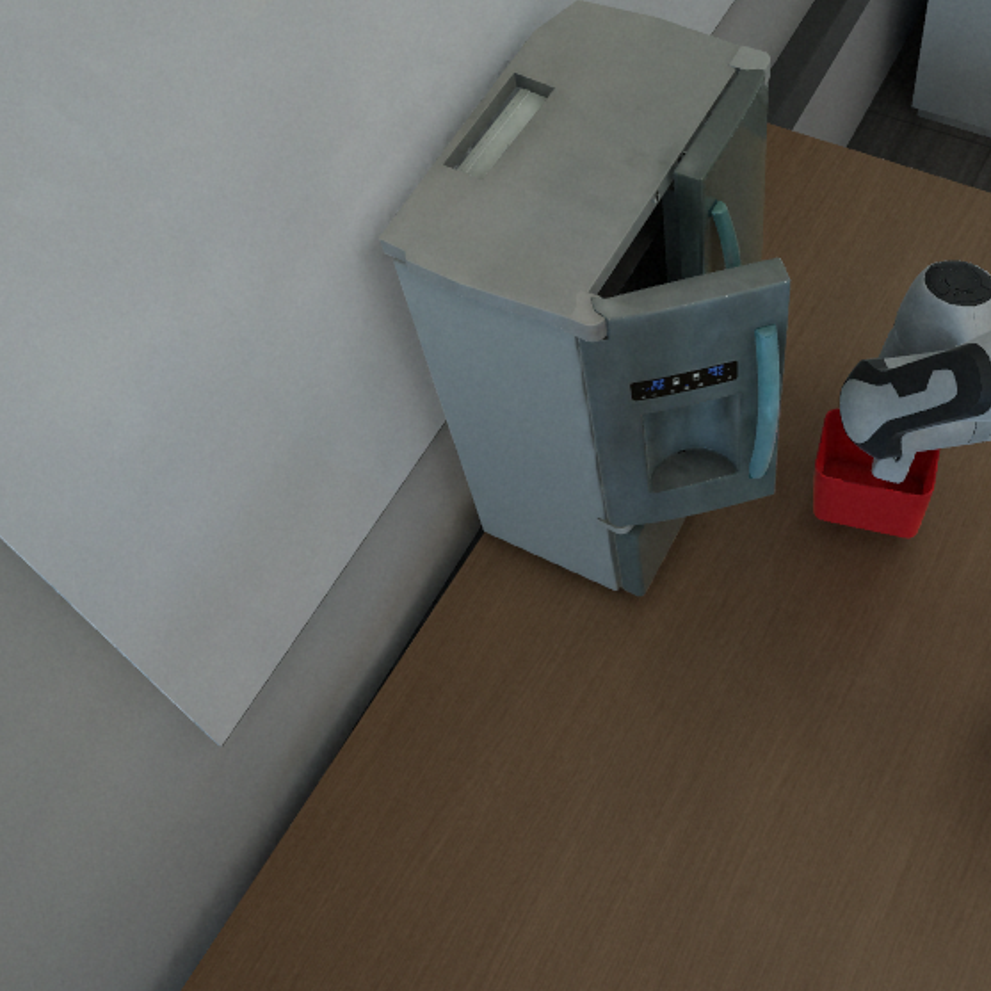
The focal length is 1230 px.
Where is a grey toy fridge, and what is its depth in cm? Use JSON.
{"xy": [547, 285], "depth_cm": 108.5}
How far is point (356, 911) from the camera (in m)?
1.332
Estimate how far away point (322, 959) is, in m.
1.307
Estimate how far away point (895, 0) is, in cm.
289.4
